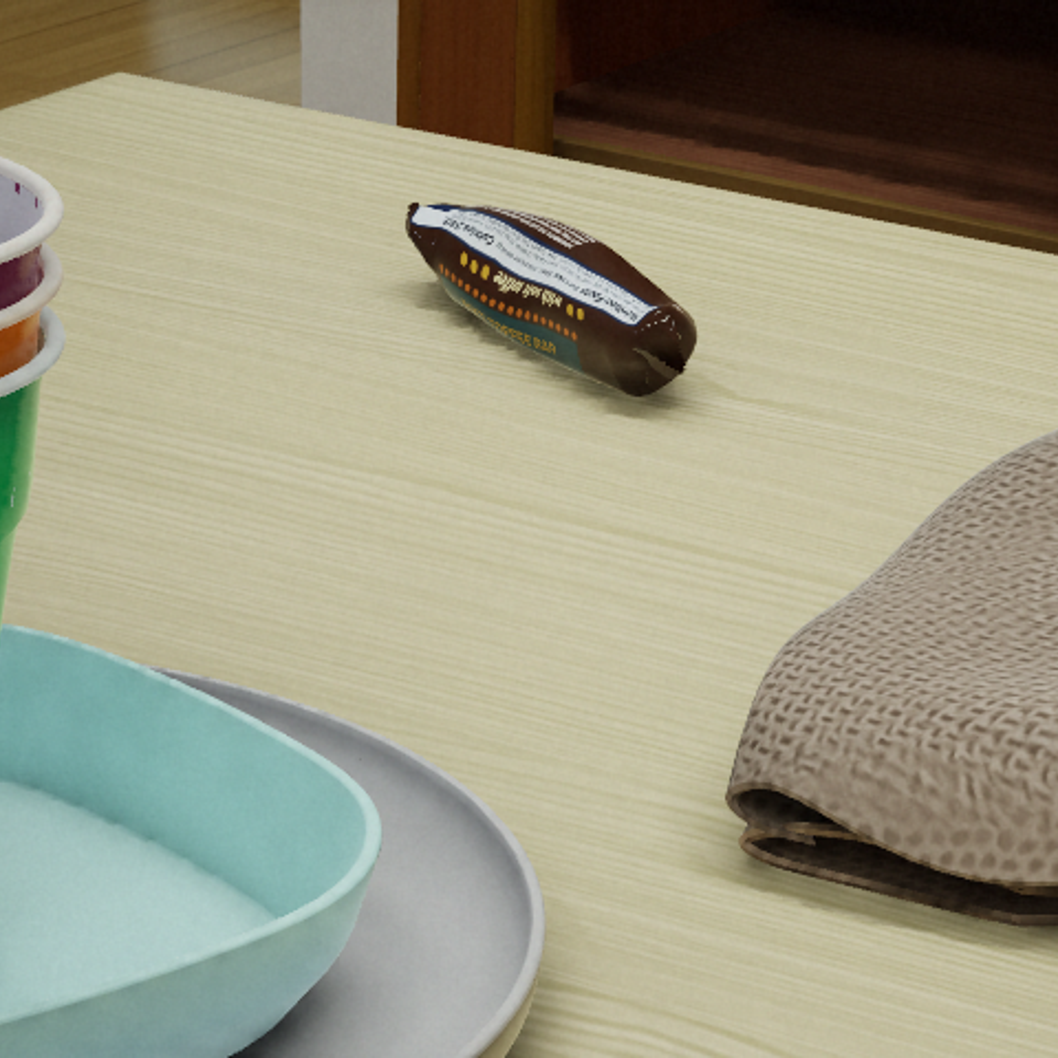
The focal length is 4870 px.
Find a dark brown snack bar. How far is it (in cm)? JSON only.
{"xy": [565, 272], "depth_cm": 126.6}
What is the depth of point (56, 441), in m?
1.191
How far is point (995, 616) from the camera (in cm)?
100.1
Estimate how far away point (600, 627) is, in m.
1.089
